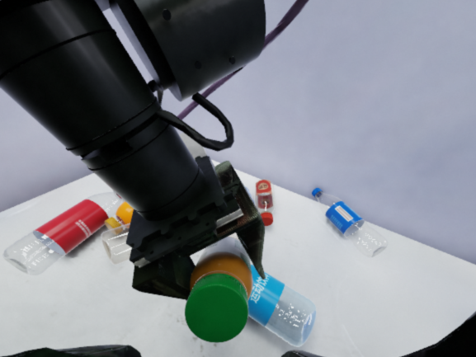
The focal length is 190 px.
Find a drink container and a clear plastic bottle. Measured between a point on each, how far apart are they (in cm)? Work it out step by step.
Drink container: pixel (261, 185), depth ≈ 54.3 cm
Clear plastic bottle: pixel (36, 245), depth ≈ 31.7 cm
Gap in the image plane ≈ 41.1 cm
Depth gap = 54.3 - 31.7 = 22.6 cm
Distance = √(gap in the image plane² + depth gap²) = √(41.1² + 22.6²) = 46.9 cm
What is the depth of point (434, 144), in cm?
43.2
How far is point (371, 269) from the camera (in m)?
0.455
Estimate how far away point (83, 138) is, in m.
0.092
